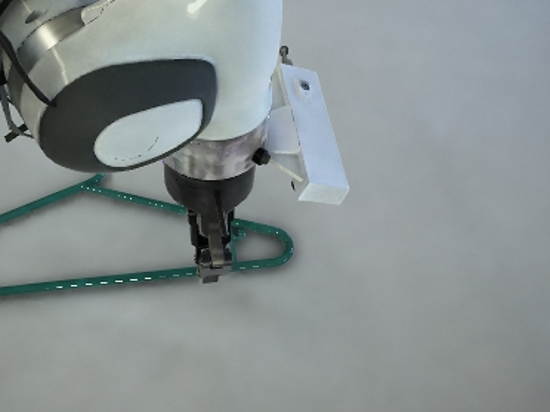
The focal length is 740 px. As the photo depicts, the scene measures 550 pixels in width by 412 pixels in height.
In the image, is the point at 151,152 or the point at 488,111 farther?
the point at 488,111

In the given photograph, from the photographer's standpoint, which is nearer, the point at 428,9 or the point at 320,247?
the point at 320,247

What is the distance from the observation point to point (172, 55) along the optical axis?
0.426 meters

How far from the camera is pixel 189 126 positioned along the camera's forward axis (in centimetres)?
45.4

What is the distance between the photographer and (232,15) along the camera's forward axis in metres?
0.427

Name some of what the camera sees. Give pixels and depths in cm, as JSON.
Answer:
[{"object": "green coat hanger", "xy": [40, 288], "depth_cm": 70.0}]

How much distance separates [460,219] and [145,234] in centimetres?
34.0

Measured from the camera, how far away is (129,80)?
41.2 cm

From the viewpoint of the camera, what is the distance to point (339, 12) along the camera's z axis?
995 millimetres

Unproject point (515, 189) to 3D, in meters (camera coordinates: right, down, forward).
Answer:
(0.274, -0.019, 0.836)

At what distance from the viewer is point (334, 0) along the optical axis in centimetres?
100.9

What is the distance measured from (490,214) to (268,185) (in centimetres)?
24.7

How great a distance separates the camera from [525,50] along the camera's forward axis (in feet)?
3.224

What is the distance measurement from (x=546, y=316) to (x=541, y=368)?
58 millimetres

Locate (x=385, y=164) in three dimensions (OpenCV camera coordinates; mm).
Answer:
(126, -48, 841)

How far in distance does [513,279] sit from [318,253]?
20.5cm

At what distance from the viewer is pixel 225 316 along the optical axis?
0.710 m

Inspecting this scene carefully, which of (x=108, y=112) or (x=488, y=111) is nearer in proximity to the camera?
(x=108, y=112)
